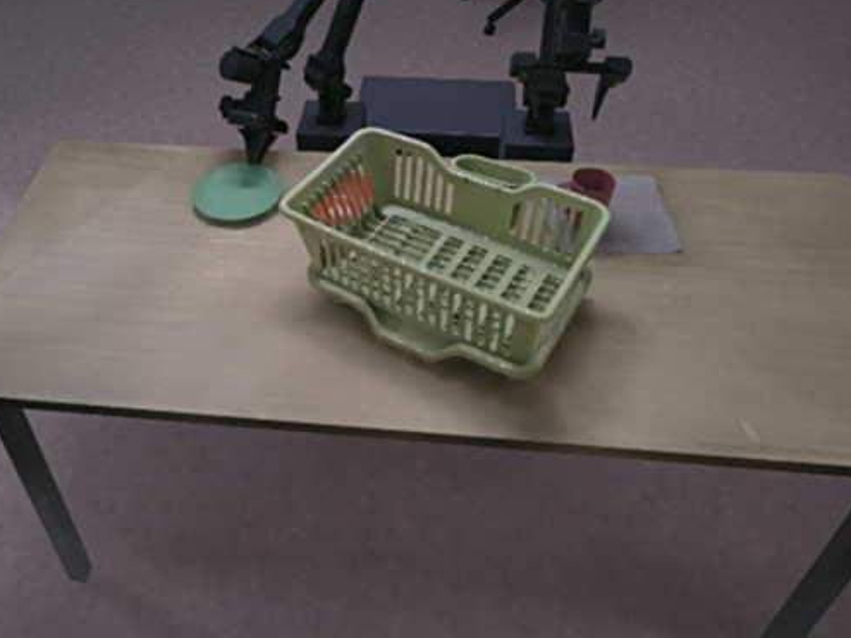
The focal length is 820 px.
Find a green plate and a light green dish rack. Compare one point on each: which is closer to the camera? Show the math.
Green plate: at (212, 193), depth ≈ 164.4 cm
Light green dish rack: at (411, 245), depth ≈ 143.2 cm
Comparison: 143.2 < 164.4
Closer to the camera: light green dish rack
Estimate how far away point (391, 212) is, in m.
1.50
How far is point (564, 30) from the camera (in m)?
1.33
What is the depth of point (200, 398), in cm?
126.5
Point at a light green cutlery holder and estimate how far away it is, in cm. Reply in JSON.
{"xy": [471, 167], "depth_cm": 146.1}
